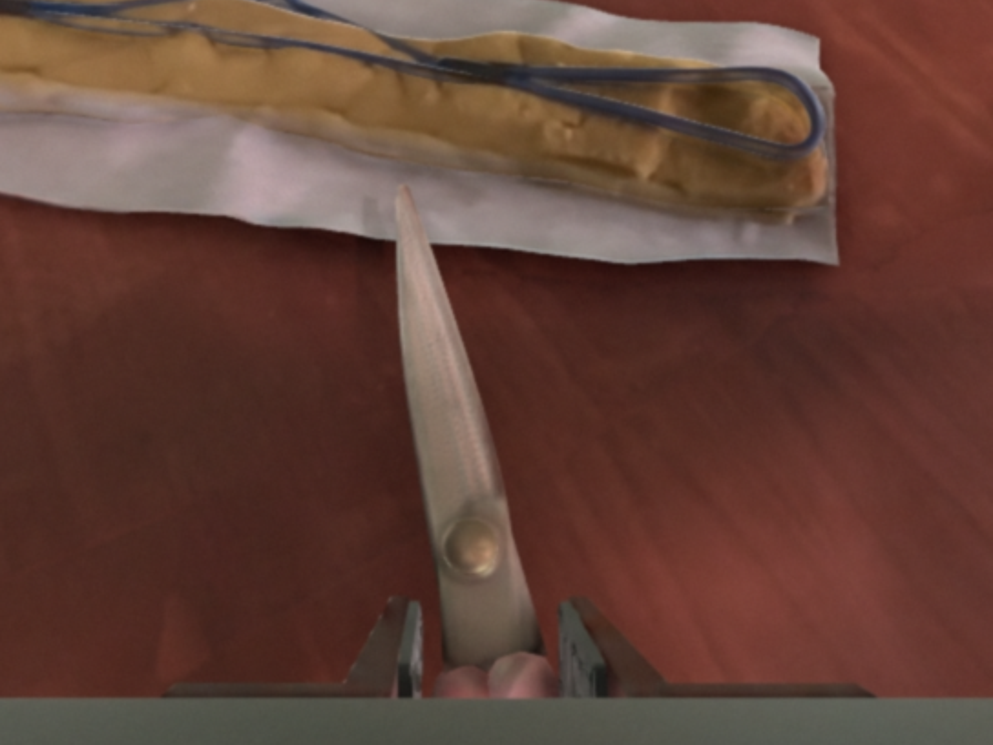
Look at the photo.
how far left-right is the padded fabric panel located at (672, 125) relative to the hand
1: 6.7 cm right
2: 6.7 cm left
1

If the end effector should aim straight at the pink handled scissors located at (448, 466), what in-plane move is needed?
1: 0.9 cm left / 3.8 cm down
2: 0.9 cm left / 3.8 cm up
2

Tell me whether the padded fabric panel is above or below the gripper axis in the wrist view, and how far.
1: 14.4 cm down
2: 14.4 cm up
2

What's the remaining forward stroke to the pink handled scissors?
1: 1.4 cm
2: 2.5 cm
1

Measured only along the gripper's pointing direction, how far away from the fingertips is the padded fabric panel?
1: 10.0 cm
2: 14.7 cm
3: 6.8 cm
1

